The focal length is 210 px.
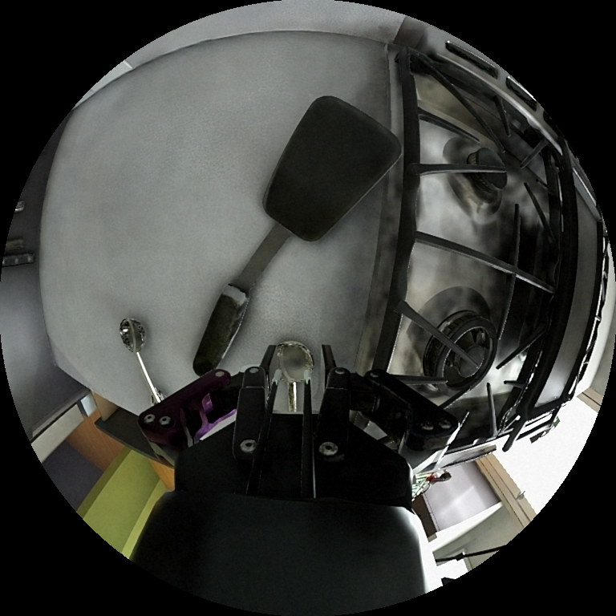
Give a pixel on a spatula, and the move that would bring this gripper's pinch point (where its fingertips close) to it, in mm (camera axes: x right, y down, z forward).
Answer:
(310, 175), offset (8, -142, -13)

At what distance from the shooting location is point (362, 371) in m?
0.208

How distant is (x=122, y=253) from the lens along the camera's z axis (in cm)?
18.7

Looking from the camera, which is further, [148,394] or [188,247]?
[148,394]

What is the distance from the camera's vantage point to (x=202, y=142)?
0.160m

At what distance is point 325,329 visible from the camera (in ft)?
0.684

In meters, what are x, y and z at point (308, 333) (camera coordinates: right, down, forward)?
(0.000, 0.025, 0.209)

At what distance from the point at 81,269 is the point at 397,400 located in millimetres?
417

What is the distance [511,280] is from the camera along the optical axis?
0.151m

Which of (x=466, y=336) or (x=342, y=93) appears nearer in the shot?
(x=342, y=93)

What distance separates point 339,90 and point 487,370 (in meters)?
0.396

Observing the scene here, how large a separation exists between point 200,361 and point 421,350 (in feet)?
0.846

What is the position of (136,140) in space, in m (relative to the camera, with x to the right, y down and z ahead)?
(-0.224, -0.219, 0.150)

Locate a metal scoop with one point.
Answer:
(133, 331)

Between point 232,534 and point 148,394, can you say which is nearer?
point 232,534

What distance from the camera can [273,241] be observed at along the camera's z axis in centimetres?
18.6

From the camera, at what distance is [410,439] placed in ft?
0.205

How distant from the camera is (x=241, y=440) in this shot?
0.058 meters

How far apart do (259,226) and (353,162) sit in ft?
0.333
